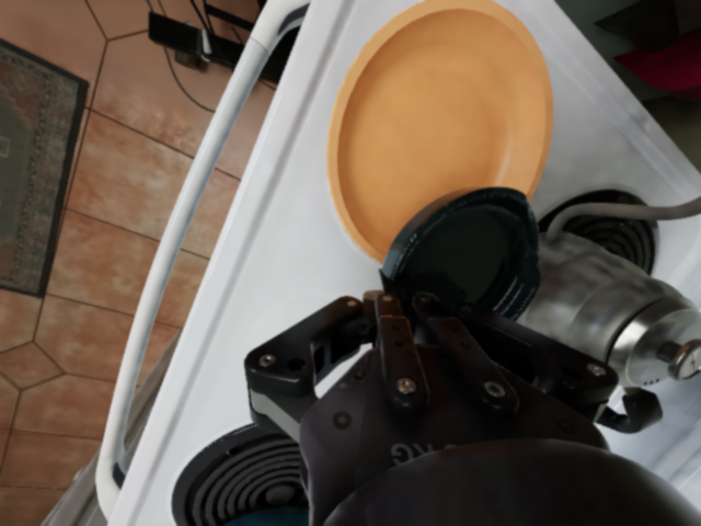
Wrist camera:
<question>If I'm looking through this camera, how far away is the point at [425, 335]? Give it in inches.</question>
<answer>It's roughly 4.3 inches from the lens.</answer>
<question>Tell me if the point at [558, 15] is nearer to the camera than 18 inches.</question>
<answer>yep</answer>
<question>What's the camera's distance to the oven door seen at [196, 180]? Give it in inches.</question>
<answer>Roughly 9.8 inches.</answer>
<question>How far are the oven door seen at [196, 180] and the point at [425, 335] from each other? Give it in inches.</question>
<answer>Roughly 10.1 inches.</answer>
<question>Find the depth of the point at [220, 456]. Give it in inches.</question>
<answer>The depth is 11.3 inches.</answer>
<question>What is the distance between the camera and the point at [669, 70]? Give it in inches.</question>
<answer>Roughly 17.3 inches from the viewpoint.</answer>
